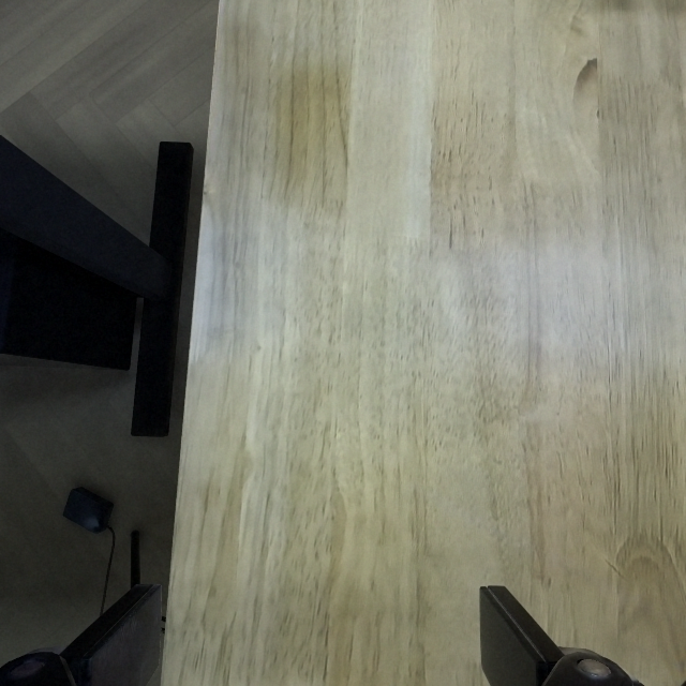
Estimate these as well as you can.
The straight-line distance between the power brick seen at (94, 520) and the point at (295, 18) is 91.1 centimeters.
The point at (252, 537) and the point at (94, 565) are 83.9 centimeters apart.
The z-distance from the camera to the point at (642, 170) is 27.7 centimeters.
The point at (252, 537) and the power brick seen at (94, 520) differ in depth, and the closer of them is the point at (252, 537).
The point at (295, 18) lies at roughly 29.4 centimeters from the camera.
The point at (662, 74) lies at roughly 28.5 centimeters from the camera.
